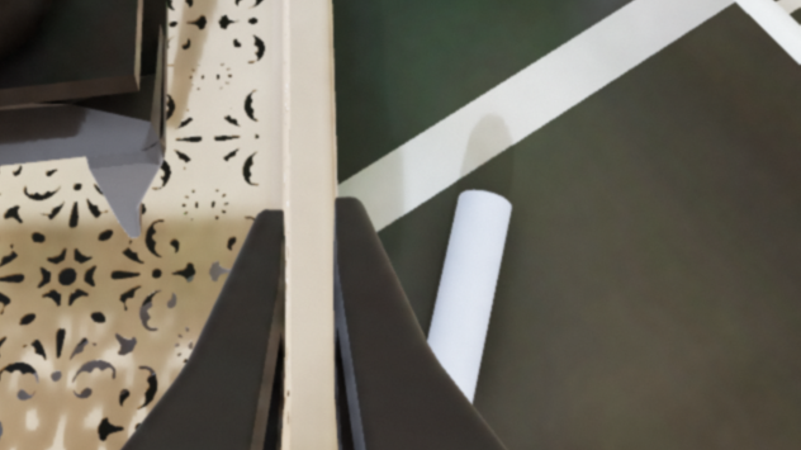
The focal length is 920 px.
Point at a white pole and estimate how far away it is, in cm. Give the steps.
Pixel: (458, 322)
Endpoints: (438, 289), (492, 300)
Span in pixels = sqrt((492 - 438)^2 + (300 - 289)^2) = 55 px
True span: about 1.8 cm
Distance = focal length * true span / span in pixels = 920 * 1.8 / 55 = 30.1 cm
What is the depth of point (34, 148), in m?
0.24
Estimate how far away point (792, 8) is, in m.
0.33
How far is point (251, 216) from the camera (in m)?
0.34
